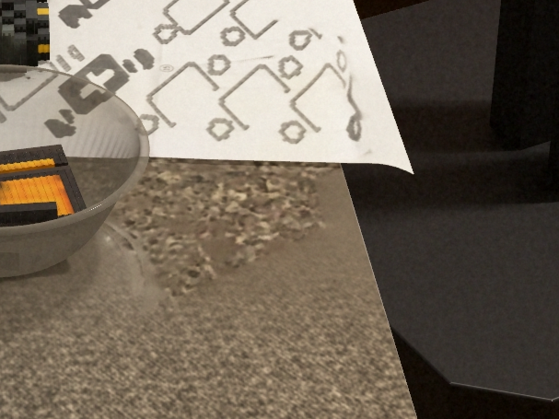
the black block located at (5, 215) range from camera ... 1.43 m
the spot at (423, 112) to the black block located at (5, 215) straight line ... 1.16 m
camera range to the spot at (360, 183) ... 2.45 m
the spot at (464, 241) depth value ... 2.38 m
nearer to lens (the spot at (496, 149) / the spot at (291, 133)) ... the spot at (291, 133)
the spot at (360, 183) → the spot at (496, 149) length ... 0.15 m
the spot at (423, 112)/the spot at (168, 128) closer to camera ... the spot at (168, 128)
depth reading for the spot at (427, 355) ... 2.23 m
